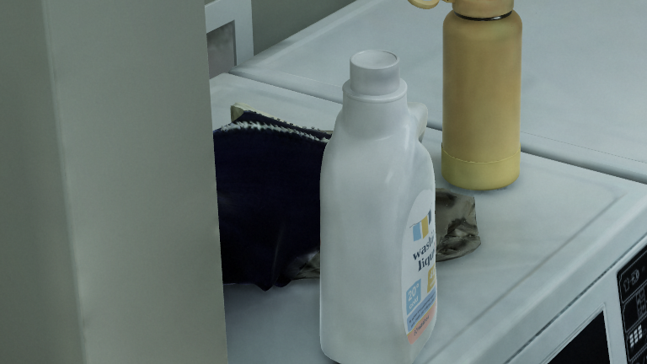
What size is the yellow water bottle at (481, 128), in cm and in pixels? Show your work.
Physical size ≈ 20.9 cm
Endpoints: (481, 190), (482, 17)
Apparent size = √((482 - 481)² + (190 - 17)²) = 173 px
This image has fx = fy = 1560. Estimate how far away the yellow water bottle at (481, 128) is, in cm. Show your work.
Depth = focal length × physical size / apparent size = 1560 × 20.9 / 173 = 188.5 cm
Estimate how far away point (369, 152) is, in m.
1.42
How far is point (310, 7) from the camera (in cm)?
252.8
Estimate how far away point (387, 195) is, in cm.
140.7
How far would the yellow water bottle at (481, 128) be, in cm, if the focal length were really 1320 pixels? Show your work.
Depth = focal length × physical size / apparent size = 1320 × 20.9 / 173 = 159.5 cm
